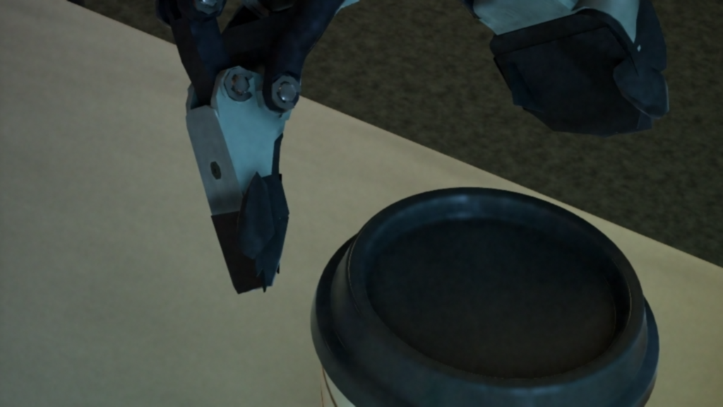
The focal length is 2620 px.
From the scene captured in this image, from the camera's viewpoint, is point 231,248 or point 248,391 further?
point 248,391

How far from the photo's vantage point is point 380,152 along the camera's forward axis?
96.9 cm

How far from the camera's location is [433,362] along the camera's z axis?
2.220 ft

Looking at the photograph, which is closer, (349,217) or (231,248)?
(231,248)

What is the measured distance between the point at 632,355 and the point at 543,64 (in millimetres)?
98

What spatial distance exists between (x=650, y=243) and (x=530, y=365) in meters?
0.269

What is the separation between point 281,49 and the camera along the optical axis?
674mm

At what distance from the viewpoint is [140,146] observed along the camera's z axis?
954mm

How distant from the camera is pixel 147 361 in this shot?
0.873 metres

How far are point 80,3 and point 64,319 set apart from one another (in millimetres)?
881

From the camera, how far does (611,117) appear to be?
0.743 meters

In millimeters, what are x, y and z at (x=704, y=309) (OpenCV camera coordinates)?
(121, 38, 927)

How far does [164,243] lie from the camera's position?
3.010ft

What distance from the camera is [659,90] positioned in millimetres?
721

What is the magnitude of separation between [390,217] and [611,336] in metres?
0.069

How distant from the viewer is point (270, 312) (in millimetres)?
898

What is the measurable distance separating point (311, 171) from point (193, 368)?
113 mm

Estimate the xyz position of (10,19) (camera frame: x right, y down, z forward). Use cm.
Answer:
(-13.4, -7.0, 100.0)

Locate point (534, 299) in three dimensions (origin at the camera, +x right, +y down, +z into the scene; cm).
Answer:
(4.7, 2.6, 70.9)

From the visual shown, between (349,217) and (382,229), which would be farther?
(349,217)

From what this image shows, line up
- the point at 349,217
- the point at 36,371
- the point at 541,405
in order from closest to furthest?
the point at 541,405
the point at 36,371
the point at 349,217

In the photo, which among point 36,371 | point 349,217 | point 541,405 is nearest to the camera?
point 541,405

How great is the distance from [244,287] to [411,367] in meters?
0.049
